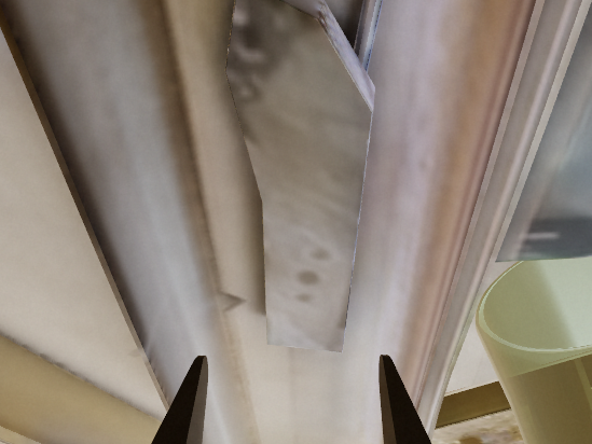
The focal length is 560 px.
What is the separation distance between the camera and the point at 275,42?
0.095 m

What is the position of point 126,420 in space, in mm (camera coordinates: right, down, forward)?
(-76, 90, 253)

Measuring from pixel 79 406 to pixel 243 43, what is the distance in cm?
19.4

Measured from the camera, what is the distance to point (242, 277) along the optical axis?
15.9 centimetres

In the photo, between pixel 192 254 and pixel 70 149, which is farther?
pixel 192 254

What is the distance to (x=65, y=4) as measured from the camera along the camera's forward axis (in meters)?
0.092

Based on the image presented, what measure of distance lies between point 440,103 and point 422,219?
1.36 inches

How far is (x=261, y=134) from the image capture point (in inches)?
4.32

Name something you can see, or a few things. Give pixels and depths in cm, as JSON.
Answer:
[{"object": "thin metal rod", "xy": [369, 11], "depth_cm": 9.9}]

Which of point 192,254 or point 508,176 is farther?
point 192,254

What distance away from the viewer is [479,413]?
456 mm

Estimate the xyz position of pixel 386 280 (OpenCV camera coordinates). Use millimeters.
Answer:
(27, 18, 166)

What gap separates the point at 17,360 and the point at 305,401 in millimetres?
114

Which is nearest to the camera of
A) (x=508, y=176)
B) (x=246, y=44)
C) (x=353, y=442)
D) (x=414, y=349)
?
(x=246, y=44)

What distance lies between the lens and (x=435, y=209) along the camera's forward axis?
0.444ft

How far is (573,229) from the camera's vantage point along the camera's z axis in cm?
15.5

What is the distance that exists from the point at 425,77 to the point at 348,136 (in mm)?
23

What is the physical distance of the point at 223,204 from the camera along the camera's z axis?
0.138 meters
